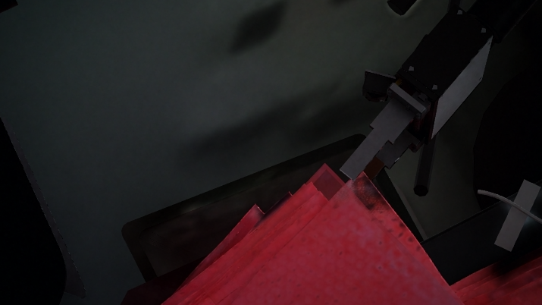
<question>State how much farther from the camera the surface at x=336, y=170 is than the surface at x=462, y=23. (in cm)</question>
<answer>74 cm</answer>
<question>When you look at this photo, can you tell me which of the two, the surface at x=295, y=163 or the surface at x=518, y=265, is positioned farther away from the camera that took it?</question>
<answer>The surface at x=295, y=163</answer>
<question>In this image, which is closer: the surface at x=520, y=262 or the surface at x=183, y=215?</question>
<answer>The surface at x=520, y=262</answer>
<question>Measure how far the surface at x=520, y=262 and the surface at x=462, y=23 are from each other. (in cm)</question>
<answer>27 cm</answer>
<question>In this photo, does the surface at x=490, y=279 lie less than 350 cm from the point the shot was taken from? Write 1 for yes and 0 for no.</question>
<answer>1</answer>
